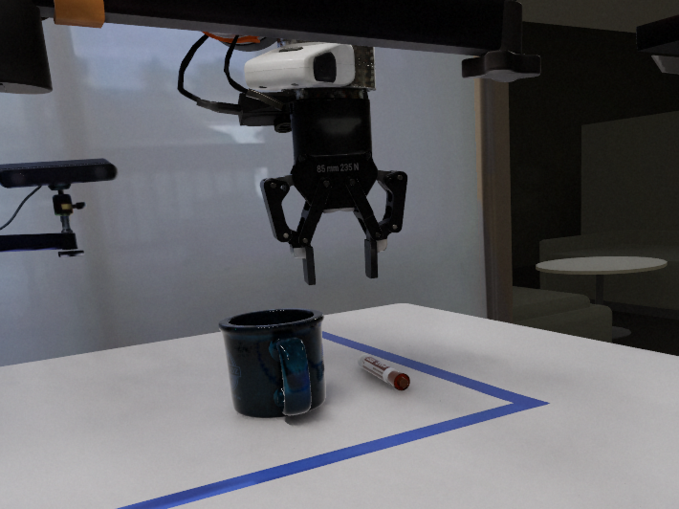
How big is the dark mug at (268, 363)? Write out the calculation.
Actual size ≈ 9.4 cm
Endpoints: (227, 368), (323, 357)
Apparent size = √((323 - 227)² + (368 - 357)²) = 97 px
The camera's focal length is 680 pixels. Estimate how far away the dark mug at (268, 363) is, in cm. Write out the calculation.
Distance = focal length × actual size / apparent size = 680 × 9.4 / 97 = 65.9 cm
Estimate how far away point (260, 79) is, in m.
0.559
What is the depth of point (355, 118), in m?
0.610
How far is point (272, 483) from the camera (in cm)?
50.7
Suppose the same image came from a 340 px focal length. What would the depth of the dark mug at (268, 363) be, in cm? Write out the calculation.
Distance = focal length × actual size / apparent size = 340 × 9.4 / 97 = 32.9 cm
